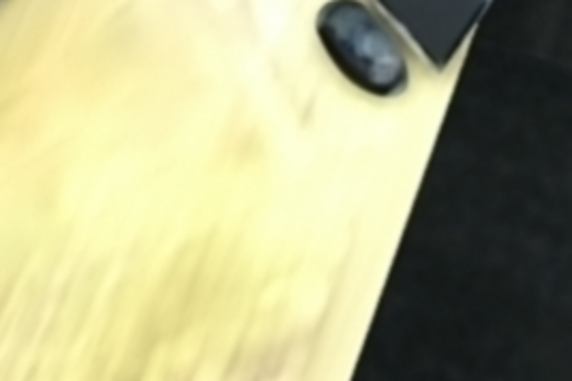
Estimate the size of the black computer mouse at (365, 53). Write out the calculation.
Actual size ≈ 10.5 cm
Endpoints: (323, 6), (401, 93)
Apparent size = √((401 − 323)² + (93 − 6)²) = 117 px
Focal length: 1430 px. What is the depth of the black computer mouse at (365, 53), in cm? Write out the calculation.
Distance from the camera = focal length × actual size / apparent size = 1430 × 10.5 / 117 = 128.3 cm
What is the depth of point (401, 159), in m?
1.267
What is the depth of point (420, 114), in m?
1.280
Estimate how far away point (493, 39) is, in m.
2.086
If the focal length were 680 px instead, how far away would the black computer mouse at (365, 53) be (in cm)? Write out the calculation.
Distance from the camera = focal length × actual size / apparent size = 680 × 10.5 / 117 = 61.0 cm
